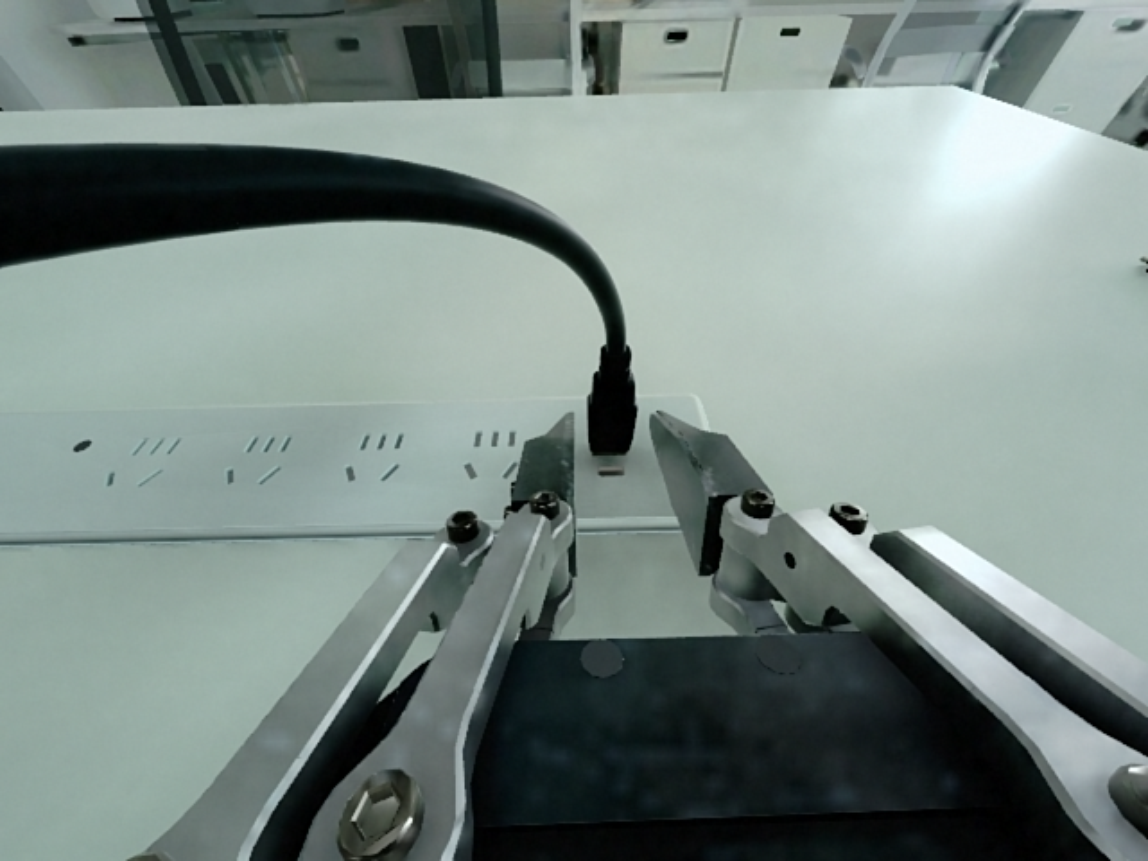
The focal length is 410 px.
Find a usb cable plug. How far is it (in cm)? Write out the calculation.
Pixel: (608, 427)
Edge pixels: (587, 400), (636, 400)
Size in pixels = 636 - 587 = 49 px
Actual size ≈ 1.5 cm
Depth = focal length × actual size / size in pixels = 410 × 1.5 / 49 = 12.6 cm
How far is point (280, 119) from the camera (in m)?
0.486
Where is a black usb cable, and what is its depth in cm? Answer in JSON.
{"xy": [158, 194], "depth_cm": 2.5}
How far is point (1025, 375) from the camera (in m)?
0.173
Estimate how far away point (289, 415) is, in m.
0.160
